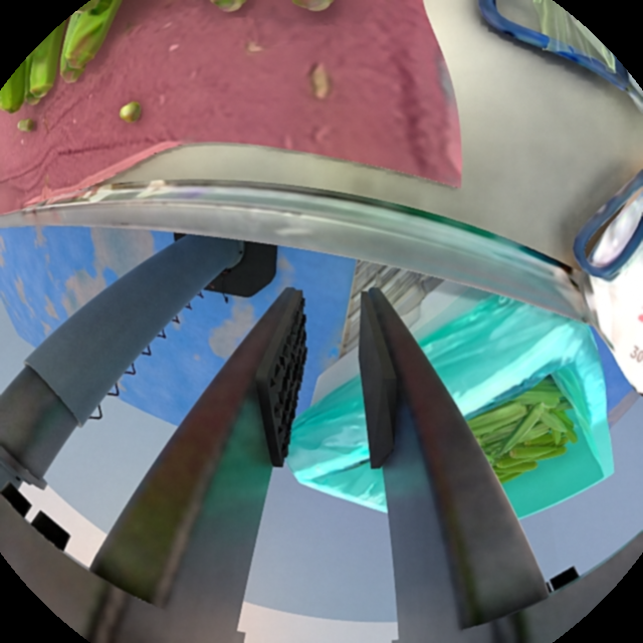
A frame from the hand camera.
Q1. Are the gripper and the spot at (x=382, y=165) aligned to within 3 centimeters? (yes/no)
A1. No.

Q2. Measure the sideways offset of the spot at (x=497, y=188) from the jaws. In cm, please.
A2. Right 7.7 centimeters.

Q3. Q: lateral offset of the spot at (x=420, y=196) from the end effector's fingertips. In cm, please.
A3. Right 3.9 centimeters.

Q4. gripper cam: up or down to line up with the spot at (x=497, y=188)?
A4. Up.

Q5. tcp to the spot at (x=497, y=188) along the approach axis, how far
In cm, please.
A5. Approx. 3.4 centimeters.

